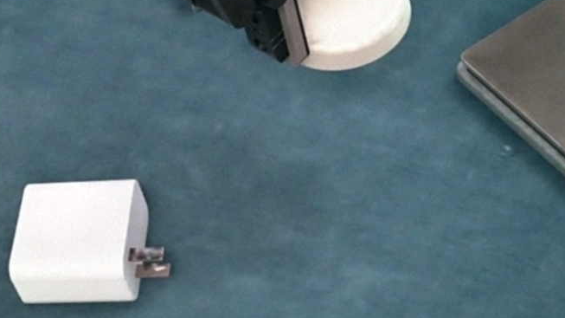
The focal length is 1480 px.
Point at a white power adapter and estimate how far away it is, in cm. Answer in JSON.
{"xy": [96, 218], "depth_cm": 64.3}
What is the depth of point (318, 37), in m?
0.573
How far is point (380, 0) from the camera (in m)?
0.577
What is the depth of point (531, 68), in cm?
65.3
